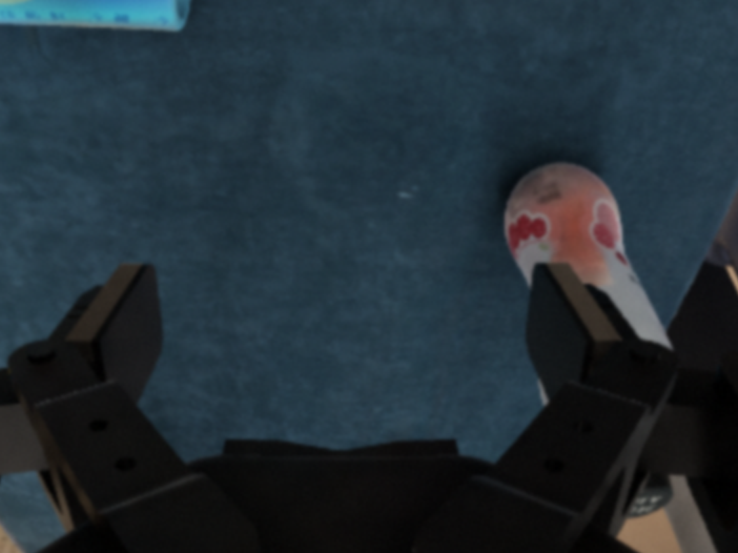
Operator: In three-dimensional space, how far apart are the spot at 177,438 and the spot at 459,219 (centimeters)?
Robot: ~36 centimeters
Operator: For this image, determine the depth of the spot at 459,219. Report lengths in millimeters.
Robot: ~438 millimeters
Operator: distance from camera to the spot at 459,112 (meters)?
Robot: ~0.38 meters
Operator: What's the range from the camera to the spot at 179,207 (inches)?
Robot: ~17 inches
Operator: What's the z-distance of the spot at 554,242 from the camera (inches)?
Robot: ~14 inches
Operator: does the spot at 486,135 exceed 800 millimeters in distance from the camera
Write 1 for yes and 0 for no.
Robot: 0
